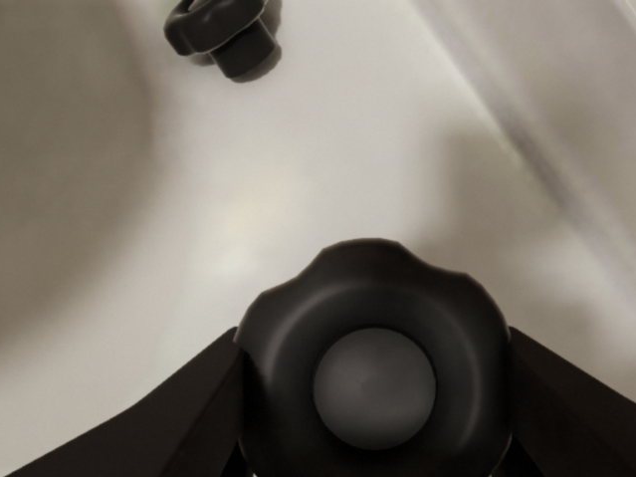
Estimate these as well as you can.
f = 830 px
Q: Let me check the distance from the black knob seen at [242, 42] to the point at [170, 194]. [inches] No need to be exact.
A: 2
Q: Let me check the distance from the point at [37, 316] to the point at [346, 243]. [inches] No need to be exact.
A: 8
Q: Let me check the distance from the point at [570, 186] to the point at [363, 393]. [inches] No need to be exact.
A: 7
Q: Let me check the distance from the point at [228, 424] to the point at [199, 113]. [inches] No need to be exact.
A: 8
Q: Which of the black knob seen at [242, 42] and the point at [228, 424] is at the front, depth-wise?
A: point at [228, 424]
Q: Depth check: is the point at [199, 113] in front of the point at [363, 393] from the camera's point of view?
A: no
